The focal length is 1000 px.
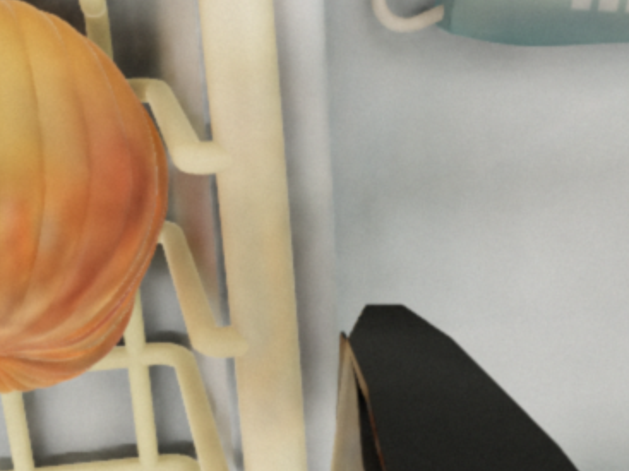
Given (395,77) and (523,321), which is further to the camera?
(523,321)

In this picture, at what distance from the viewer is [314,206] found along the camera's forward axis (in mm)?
134

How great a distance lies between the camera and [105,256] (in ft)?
0.419

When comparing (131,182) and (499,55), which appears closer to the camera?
(131,182)

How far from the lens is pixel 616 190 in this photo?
0.210 m

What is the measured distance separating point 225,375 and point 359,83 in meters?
0.066

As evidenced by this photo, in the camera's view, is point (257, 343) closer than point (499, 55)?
Yes

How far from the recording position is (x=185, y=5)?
13.6cm

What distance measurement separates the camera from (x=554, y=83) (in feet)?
0.656

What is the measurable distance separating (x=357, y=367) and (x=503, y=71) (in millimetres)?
119

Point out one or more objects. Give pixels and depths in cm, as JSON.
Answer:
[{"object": "orange ribbed toy", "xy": [57, 151], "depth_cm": 12.4}, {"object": "yellow dish rack", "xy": [245, 201], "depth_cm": 12.5}, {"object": "spatula", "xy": [564, 0], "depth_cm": 18.3}]

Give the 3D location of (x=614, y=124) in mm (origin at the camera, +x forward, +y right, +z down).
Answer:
(205, 57, -21)

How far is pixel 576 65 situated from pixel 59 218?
4.53 inches

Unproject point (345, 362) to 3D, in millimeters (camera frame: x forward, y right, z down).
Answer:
(96, 3, 12)

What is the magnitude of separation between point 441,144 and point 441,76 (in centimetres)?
1.3

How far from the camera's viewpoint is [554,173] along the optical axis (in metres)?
0.206

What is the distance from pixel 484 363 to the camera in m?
0.218

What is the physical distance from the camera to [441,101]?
197 millimetres
